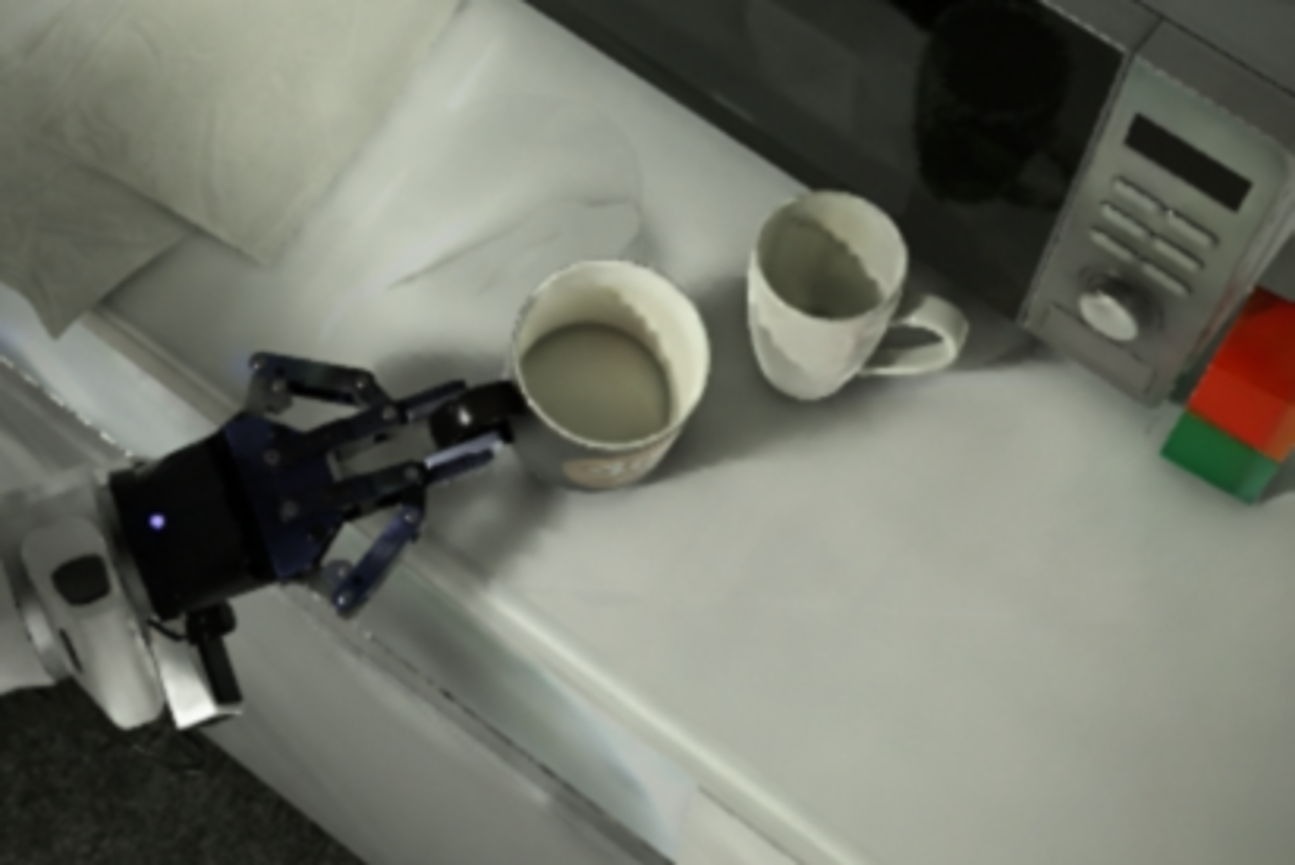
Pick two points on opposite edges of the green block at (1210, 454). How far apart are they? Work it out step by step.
Real size ≈ 5.0 cm
Edge pixels: (1169, 432), (1266, 485)
Apparent size = √((1266 - 1169)² + (485 - 432)²) = 111 px
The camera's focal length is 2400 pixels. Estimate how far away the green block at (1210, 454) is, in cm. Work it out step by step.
Depth = focal length · real size / apparent size = 2400 · 5.0 / 111 = 108.1 cm
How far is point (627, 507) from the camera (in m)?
1.151
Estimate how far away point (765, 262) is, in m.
1.141
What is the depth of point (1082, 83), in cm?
100.2
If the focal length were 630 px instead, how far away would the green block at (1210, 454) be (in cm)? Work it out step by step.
Depth = focal length · real size / apparent size = 630 · 5.0 / 111 = 28.4 cm
